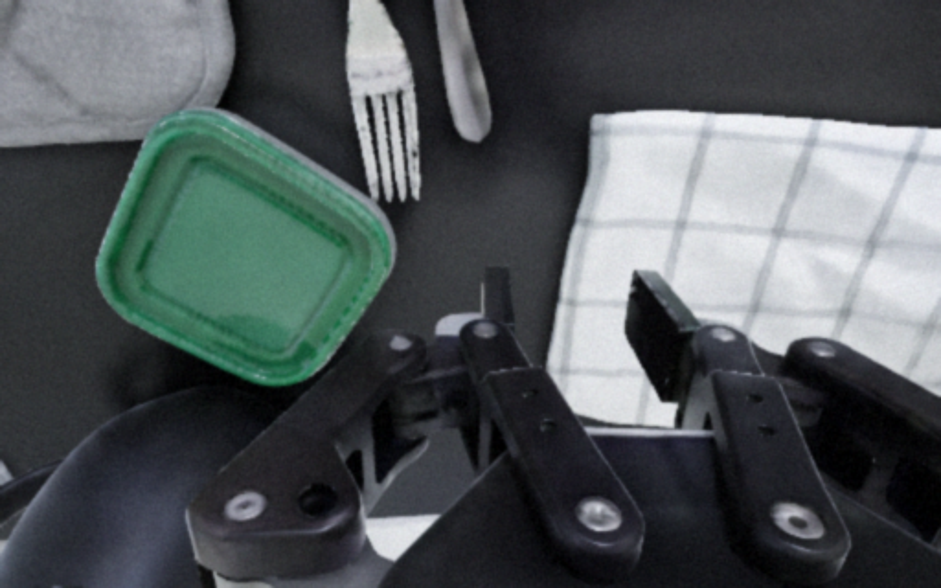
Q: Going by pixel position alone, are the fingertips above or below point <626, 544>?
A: The fingertips appear above point <626, 544> in the image.
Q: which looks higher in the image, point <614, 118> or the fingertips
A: Point <614, 118> is higher in the image.
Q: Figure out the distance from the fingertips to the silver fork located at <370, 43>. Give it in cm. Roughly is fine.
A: 11 cm in a straight line.
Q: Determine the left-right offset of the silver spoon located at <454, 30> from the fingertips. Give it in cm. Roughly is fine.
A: Estimate: 3 cm to the left.
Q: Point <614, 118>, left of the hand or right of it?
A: Right for point <614, 118>.
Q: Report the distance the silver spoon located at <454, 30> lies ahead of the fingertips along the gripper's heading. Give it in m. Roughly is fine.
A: 0.05 m forward.
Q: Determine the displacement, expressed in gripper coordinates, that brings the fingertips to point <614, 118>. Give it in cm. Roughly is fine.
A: It's 2 cm to the right, 4 cm up and 6 cm forward in the gripper's frame.
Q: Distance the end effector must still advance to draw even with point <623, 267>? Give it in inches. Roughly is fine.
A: Around 2 in to go.
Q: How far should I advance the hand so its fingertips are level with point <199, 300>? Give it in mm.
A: About 33 mm.
